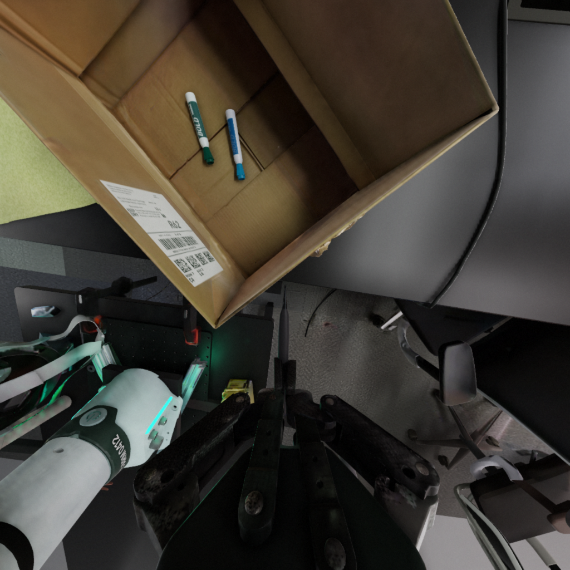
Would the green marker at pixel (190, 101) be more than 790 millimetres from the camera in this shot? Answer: No.
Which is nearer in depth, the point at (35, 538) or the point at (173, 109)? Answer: The point at (35, 538).
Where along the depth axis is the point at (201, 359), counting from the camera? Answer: ~468 millimetres.
